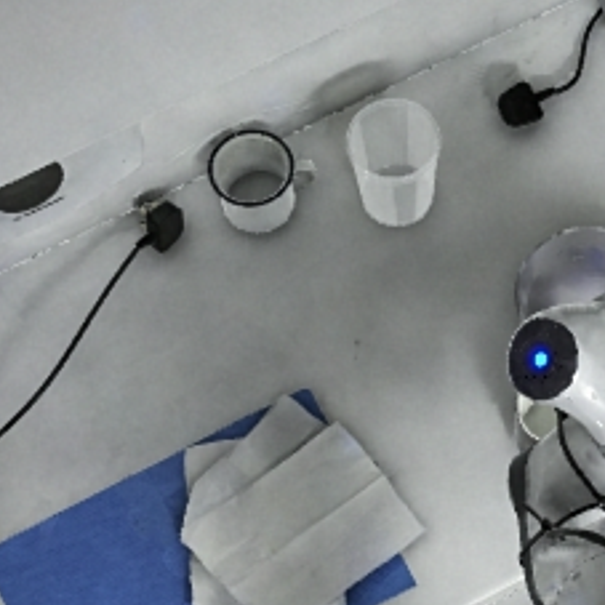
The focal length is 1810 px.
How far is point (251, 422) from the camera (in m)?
1.929
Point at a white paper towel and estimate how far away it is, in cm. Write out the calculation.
Location: (283, 539)
Endpoints: (225, 588), (383, 474)
Span in pixels = sqrt((383 - 225)**2 + (588 - 474)**2) = 195 px
Actual span ~ 20.1 cm
Depth = focal length * actual span / span in pixels = 1810 * 20.1 / 195 = 186.6 cm
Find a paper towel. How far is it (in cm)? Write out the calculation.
Location: (211, 491)
Endpoints: (186, 505), (305, 410)
Span in pixels = sqrt((305 - 186)**2 + (505 - 410)**2) = 152 px
Actual span ~ 16.1 cm
Depth = focal length * actual span / span in pixels = 1810 * 16.1 / 152 = 191.7 cm
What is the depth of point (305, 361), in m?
1.956
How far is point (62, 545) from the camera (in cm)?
188.7
